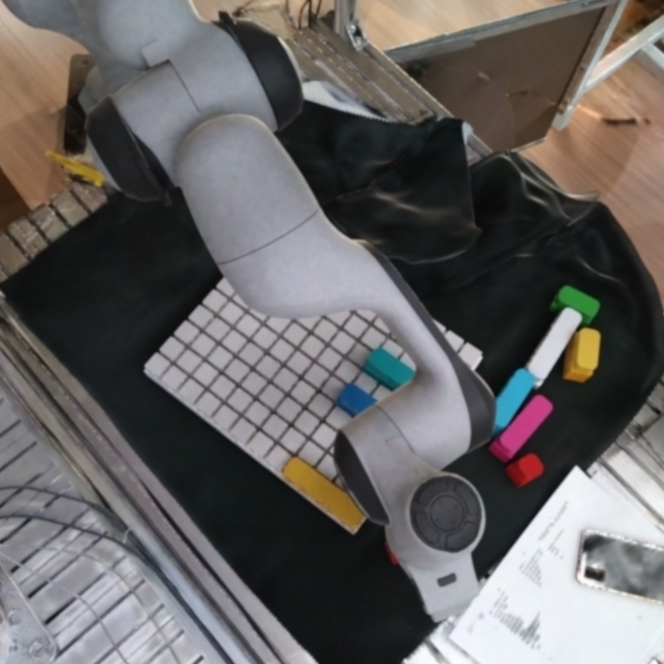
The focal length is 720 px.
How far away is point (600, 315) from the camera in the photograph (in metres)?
1.127

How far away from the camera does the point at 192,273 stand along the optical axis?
44.52 inches

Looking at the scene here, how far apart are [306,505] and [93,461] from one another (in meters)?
0.299

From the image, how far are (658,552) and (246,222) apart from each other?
2.457 feet

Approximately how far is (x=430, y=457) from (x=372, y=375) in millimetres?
328

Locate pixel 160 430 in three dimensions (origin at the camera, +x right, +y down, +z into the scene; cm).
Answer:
(-25.0, 14.4, 105.0)

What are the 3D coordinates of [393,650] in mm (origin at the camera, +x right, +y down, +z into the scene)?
(82, 423, 948)

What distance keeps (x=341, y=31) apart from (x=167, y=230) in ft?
1.596

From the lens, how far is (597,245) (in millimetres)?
1156

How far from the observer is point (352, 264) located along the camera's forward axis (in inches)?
26.42

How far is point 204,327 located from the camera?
1073 mm

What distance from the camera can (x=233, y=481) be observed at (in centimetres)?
102.6

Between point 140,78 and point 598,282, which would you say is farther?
point 598,282

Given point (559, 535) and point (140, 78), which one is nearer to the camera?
point (140, 78)

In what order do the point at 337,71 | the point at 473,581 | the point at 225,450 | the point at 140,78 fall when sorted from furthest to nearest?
the point at 337,71 → the point at 225,450 → the point at 473,581 → the point at 140,78

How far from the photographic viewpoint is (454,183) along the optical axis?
3.848 feet

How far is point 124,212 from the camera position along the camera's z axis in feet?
3.853
